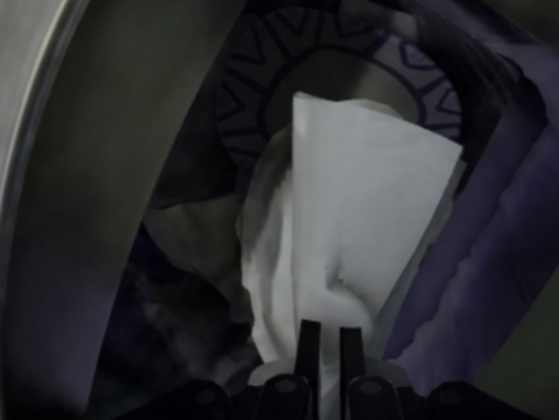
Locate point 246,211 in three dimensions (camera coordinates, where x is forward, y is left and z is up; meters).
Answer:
(0.230, 0.020, -0.001)

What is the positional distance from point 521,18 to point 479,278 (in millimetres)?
275

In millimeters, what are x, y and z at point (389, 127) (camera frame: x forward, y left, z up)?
(103, -31, 24)

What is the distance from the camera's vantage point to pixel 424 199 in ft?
0.371

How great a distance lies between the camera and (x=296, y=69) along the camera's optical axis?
24.6 centimetres

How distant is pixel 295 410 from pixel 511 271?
0.267 metres

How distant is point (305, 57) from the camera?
0.243 meters

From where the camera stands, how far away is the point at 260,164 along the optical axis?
0.722 feet

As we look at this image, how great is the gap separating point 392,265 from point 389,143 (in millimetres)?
42

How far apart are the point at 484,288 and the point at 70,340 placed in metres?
0.316

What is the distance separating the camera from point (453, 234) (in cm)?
34.3

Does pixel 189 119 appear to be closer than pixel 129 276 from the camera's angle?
Yes

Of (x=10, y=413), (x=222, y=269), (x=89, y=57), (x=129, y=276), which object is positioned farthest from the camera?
(x=129, y=276)

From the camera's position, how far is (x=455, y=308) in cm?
31.9

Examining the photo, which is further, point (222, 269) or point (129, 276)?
point (129, 276)

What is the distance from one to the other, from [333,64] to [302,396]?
8.26 inches

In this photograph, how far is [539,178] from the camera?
283 millimetres

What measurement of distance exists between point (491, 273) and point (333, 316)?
9.76 inches

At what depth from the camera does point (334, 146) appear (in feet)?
0.345

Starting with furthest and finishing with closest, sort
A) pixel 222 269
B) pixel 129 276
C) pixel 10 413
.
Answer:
pixel 129 276
pixel 222 269
pixel 10 413

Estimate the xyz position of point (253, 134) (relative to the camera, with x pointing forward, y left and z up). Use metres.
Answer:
(0.254, 0.018, 0.051)

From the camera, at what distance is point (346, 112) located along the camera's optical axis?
10.2 centimetres
